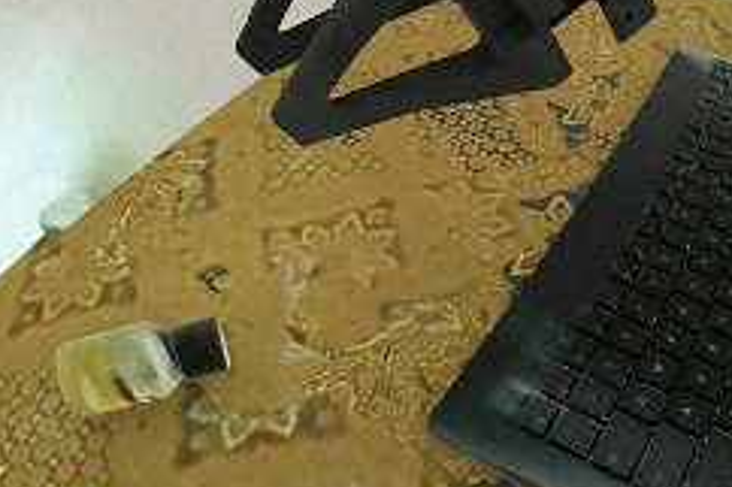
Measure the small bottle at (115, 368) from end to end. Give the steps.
True size ≈ 4.8 cm
Endpoints: (60, 384), (174, 353)
Apparent size = √((174 - 60)² + (384 - 353)²) = 118 px
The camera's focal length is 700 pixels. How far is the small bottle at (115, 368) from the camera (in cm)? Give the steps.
Distance = focal length · true size / apparent size = 700 · 4.8 / 118 = 28.5 cm
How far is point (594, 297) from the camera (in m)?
0.280
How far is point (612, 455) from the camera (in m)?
0.229
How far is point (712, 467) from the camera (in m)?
0.216
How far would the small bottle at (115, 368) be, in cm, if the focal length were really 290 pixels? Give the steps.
Distance = focal length · true size / apparent size = 290 · 4.8 / 118 = 11.8 cm
